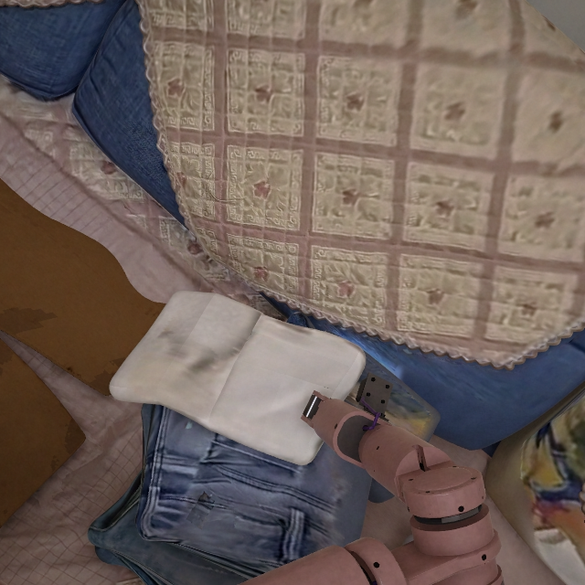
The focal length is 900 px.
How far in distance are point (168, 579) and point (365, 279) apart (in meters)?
0.46

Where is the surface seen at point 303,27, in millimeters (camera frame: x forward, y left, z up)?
(1095, -13, 323)

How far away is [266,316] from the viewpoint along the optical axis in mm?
1058

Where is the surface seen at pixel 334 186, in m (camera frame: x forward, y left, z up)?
(1.176, -0.054, 0.138)

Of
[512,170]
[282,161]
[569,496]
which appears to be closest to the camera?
[512,170]

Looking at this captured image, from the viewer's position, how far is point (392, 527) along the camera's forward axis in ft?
4.23

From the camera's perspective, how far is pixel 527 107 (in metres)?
1.08

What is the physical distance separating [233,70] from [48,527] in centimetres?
61.1

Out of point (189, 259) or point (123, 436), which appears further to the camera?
point (189, 259)

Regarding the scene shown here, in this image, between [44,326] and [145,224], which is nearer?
[44,326]

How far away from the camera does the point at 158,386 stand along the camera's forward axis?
977mm

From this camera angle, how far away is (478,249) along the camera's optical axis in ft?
3.81

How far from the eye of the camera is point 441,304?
120.6 cm

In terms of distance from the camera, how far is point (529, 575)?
1366 mm

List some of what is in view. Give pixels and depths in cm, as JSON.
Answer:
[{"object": "white folded cloth", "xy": [215, 384], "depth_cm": 99.4}]

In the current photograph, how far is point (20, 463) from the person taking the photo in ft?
3.53

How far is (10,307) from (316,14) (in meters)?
0.53

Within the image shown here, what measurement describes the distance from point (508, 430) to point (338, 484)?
14.33 inches
